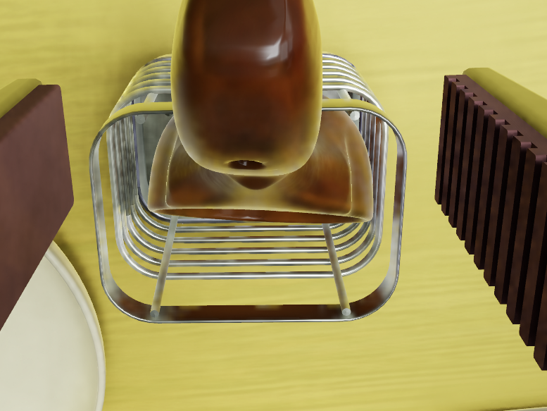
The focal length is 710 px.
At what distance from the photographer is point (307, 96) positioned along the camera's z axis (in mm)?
108

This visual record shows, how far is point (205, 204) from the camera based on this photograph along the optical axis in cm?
22.2

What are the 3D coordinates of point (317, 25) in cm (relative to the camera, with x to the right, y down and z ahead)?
(0.7, -2.8, 10.9)

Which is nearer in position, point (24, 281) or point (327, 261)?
point (24, 281)

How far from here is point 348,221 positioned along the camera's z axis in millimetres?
284

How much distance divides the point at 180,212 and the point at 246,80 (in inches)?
7.57

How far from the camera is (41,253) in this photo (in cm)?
9.2

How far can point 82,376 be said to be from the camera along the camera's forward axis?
35.7 centimetres

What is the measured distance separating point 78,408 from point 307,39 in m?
0.307

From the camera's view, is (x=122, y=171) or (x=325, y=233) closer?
(x=122, y=171)

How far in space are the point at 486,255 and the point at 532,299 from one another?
0.014 meters

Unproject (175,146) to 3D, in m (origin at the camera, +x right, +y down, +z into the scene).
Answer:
(-0.033, -0.020, 0.235)

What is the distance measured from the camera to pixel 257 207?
218 millimetres

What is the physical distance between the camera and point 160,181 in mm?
245

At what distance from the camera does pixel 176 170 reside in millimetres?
227

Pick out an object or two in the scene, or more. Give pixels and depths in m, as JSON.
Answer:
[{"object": "silver wire utensil holder", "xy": [136, 130], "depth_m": 0.294}]

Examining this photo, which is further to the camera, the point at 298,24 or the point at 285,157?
the point at 285,157

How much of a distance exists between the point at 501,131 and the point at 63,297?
0.970 ft
